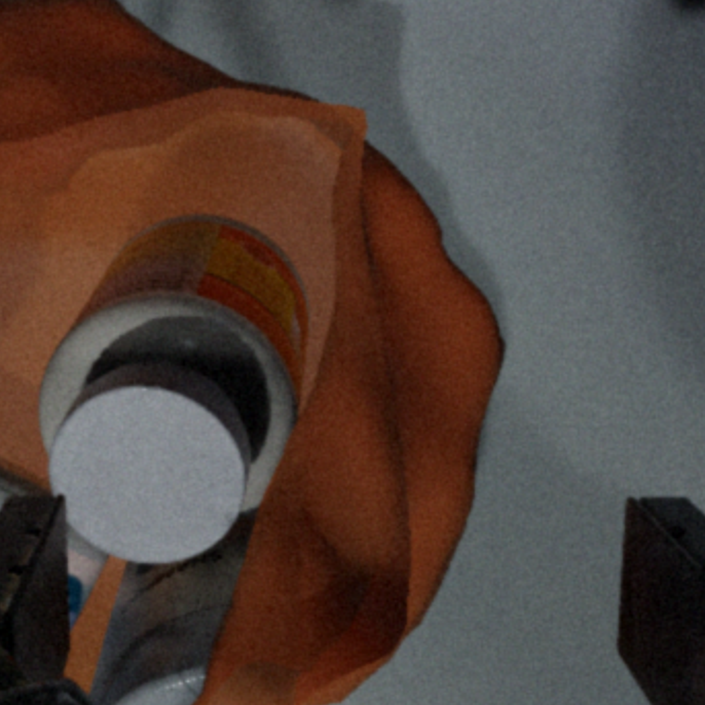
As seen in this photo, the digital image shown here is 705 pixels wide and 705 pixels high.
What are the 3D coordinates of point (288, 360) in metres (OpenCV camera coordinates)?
(-0.014, 0.002, 0.272)

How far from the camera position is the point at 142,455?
240 mm

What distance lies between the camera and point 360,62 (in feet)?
1.03

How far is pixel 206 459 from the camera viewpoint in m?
0.24

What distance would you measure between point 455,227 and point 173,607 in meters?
0.13

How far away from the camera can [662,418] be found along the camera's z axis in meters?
0.35

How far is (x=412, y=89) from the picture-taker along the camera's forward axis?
316mm

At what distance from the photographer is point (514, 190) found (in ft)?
1.07

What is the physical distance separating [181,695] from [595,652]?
0.563 ft

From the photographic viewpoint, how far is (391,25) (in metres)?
0.31

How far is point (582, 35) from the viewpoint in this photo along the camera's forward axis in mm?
313

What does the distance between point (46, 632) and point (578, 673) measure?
0.27 m

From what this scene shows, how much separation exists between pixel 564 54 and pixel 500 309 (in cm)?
6.7

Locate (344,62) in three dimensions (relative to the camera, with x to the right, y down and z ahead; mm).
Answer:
(-2, -72, 313)

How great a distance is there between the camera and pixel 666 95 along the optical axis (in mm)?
318

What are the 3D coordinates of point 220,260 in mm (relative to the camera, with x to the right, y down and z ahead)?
(-30, -21, 287)

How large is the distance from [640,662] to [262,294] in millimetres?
150
